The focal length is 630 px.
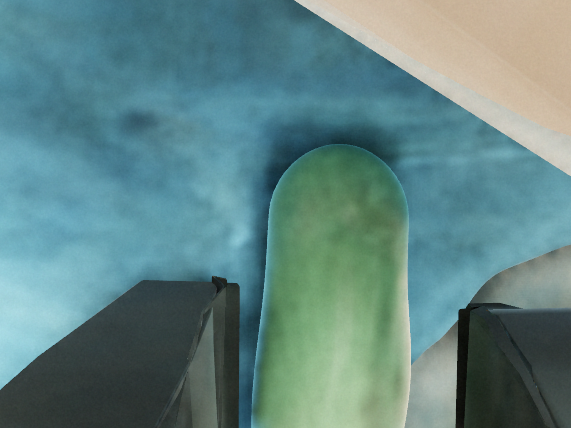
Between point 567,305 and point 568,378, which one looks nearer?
point 568,378

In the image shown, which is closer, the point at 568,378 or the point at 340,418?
the point at 568,378

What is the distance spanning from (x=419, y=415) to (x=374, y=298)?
5.0cm

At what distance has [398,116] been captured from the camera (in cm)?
6.6

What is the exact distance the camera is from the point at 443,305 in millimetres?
100

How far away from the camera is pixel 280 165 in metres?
0.077

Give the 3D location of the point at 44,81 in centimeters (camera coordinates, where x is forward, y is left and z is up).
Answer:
(6.4, 2.4, 1.3)

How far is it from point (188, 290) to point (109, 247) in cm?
1.2

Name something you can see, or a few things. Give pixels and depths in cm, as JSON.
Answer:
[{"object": "green toy cucumber", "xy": [340, 306], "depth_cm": 6.5}]

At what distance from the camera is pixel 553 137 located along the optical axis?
1.7 centimetres

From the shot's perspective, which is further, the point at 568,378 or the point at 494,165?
the point at 494,165

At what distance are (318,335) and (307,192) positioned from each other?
0.015 metres

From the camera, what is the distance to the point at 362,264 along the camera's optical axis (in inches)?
2.51

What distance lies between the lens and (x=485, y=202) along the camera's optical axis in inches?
3.14

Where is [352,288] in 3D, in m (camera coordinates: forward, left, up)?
(0.064, -0.007, -0.008)

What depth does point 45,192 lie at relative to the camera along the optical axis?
0.070m

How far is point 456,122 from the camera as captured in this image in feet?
0.216

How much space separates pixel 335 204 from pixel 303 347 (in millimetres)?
17
